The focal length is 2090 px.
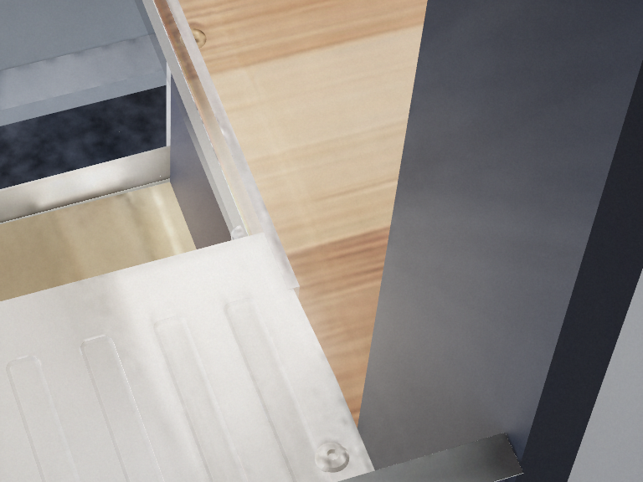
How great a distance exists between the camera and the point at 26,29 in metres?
0.957

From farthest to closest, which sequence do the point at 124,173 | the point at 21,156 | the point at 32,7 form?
the point at 21,156
the point at 32,7
the point at 124,173

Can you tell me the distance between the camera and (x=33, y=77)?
0.978m

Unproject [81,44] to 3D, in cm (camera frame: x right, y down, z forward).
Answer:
(-11.3, -9.2, 98.0)

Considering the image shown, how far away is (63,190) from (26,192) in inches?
0.43

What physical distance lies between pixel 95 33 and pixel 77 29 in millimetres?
10

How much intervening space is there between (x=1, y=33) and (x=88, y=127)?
252 mm

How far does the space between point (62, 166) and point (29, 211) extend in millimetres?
570

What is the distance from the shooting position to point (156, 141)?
3.938 feet

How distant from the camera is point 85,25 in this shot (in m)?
0.970

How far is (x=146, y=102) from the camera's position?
121.6cm

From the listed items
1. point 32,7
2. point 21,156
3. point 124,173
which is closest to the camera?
point 124,173

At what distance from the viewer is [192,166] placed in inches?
23.24

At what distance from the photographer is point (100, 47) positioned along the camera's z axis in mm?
990

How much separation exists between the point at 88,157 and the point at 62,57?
20.9 centimetres

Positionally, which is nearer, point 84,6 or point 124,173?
point 124,173

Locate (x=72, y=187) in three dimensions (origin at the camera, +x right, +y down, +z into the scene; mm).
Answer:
(-75, -16, 625)

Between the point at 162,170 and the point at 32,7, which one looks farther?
the point at 32,7

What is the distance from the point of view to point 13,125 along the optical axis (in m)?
1.200

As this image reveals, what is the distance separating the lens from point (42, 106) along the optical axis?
3.197 ft

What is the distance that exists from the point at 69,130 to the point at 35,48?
0.231m

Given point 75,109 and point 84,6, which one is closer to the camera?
point 84,6

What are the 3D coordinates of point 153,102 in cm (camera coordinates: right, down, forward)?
(-9.8, -8.1, 121.6)
